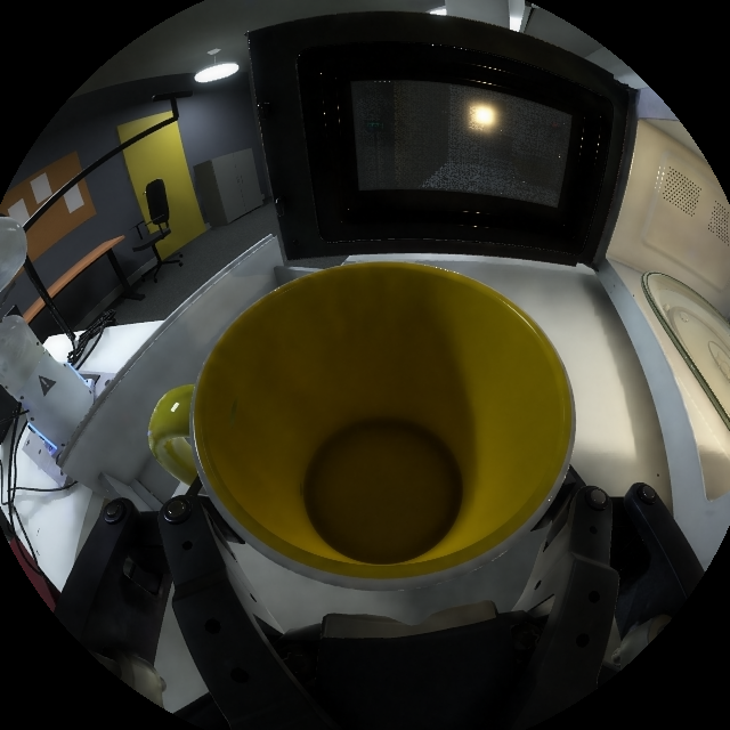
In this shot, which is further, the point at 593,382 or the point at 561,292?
the point at 561,292

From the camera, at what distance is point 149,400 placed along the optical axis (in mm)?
332

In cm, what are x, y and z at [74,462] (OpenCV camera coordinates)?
(-38.7, 13.0, 20.0)

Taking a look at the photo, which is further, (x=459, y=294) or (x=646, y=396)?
(x=646, y=396)

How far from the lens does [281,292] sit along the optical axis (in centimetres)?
7.3

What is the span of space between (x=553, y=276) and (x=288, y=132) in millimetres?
311

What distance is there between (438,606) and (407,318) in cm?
12.2

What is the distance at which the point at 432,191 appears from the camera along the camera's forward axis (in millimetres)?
217

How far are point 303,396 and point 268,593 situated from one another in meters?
0.096

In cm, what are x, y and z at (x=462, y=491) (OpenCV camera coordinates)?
(4.4, 5.8, 11.1)

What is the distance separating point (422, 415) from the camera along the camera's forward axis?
130 millimetres

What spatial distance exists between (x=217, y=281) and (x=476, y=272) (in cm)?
41.4

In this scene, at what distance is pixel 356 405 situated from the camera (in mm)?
130

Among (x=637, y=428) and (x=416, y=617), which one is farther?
(x=637, y=428)

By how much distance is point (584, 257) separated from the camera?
0.230m

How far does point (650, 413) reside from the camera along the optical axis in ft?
0.424

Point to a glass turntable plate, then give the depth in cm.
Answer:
(658, 293), 15.0 cm

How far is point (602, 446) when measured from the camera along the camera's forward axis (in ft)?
0.403
